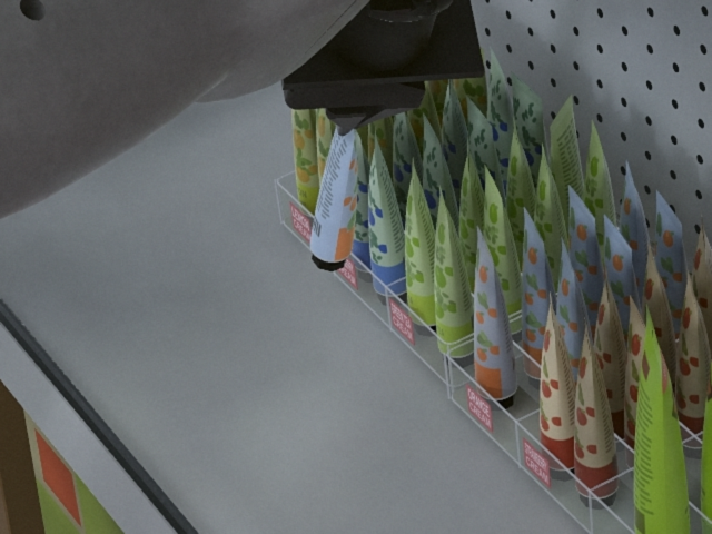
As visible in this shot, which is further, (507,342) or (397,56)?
(507,342)

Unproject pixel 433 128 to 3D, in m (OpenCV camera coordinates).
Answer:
(0.048, -0.086, 1.545)

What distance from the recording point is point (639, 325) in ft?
4.334

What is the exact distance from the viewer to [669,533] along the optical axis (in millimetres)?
1305

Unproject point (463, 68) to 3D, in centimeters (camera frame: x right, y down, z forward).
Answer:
(5.4, -9.9, 124.3)

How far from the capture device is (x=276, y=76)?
3.558 feet

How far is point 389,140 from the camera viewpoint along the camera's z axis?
1.531 meters

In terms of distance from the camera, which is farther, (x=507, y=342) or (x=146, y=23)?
(x=507, y=342)

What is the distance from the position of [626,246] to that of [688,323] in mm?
61

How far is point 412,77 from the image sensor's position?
123.8cm

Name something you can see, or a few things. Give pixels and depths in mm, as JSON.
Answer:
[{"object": "strawberry tube", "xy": [599, 464], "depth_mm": 1345}, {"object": "green tea tube", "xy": [458, 314], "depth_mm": 1444}, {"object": "small light blue tube", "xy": [338, 188], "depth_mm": 1351}]

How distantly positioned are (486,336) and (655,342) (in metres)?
0.181

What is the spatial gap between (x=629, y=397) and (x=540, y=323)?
0.090 meters

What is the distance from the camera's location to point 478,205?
145.2cm

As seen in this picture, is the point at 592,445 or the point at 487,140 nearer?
the point at 592,445

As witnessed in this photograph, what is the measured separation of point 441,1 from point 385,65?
0.084 meters

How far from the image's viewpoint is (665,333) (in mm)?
1366

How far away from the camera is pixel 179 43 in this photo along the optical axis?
0.976 metres
